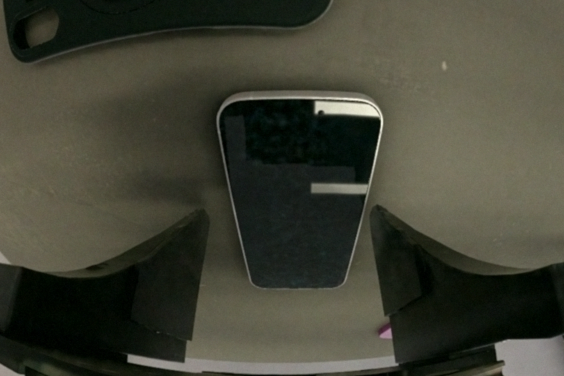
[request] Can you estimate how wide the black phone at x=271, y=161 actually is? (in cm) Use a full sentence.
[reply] A grasp on the black phone at x=271, y=161 requires a jaw opening of about 7.1 cm.
